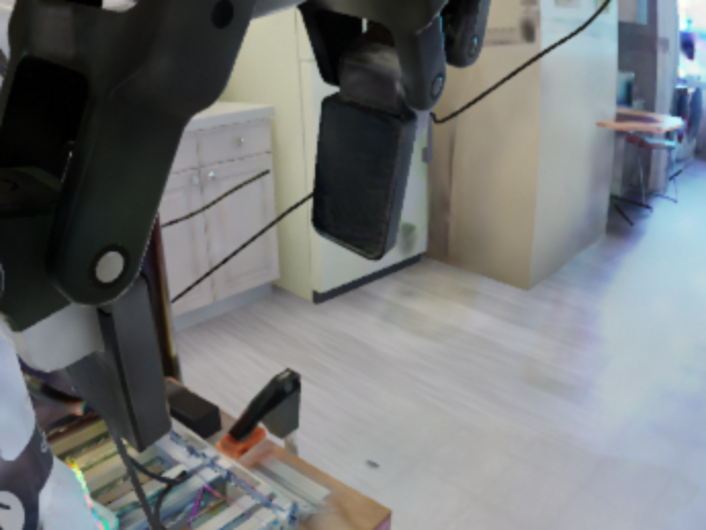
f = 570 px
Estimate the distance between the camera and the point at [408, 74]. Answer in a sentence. Its depth is about 10.8 centimeters.
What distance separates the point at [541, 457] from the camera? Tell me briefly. About 164.9 centimeters.
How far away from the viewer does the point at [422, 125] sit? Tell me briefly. 13.2 centimeters from the camera.
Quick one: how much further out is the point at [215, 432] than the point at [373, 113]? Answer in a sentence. Depth difference is 45.4 centimeters.
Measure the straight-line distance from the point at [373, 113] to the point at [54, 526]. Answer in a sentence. It's about 33.2 centimeters.
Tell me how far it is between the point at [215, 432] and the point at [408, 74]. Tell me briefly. Approximately 53.6 centimeters.
